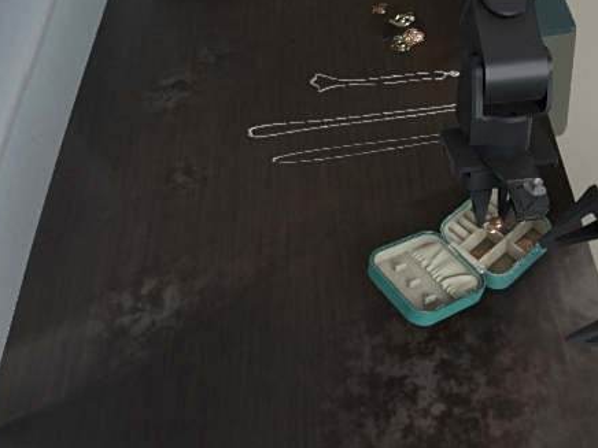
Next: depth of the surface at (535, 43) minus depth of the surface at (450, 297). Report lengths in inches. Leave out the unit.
-5.0

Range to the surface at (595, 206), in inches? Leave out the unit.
26.0

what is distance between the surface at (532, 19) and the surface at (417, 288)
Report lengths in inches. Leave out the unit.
11.3

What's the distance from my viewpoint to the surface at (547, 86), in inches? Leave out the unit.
25.0

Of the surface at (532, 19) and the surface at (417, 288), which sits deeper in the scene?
surface at (417, 288)

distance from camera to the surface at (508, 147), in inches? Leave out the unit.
26.3

